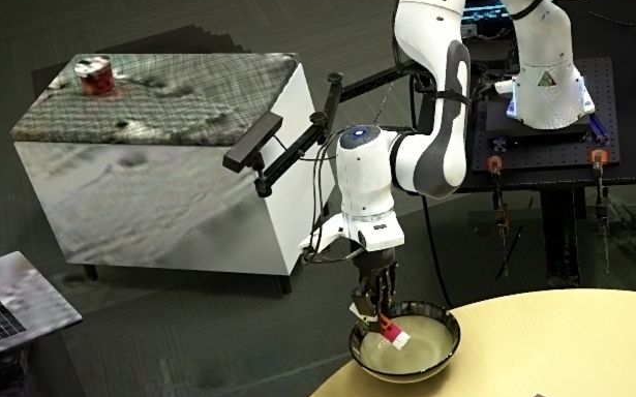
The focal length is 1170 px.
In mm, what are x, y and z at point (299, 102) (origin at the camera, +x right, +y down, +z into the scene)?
(-56, -289, 3551)

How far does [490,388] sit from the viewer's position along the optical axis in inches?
79.43

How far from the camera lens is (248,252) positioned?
3.437 m

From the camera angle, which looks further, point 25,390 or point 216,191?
point 216,191

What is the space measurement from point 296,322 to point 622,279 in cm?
93.9

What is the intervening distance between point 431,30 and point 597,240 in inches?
67.47

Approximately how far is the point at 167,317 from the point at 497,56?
1349 mm

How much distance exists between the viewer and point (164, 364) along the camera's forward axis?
335.8 cm

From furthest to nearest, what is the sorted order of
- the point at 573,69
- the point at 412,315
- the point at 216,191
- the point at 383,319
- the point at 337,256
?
the point at 337,256 > the point at 216,191 > the point at 573,69 > the point at 412,315 > the point at 383,319

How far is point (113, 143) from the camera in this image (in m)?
3.345

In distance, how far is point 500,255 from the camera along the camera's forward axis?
349.2cm

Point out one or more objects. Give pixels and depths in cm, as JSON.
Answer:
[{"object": "glue stick", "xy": [391, 330], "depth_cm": 201.2}]

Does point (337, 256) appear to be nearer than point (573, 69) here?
No

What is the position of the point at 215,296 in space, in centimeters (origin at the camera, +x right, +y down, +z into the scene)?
(-31.2, 29.8, 358.0)

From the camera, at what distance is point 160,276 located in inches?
146.29

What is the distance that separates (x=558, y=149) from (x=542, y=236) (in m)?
1.111

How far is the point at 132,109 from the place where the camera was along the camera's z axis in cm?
343.5

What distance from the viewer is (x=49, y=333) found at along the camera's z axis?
2.624m
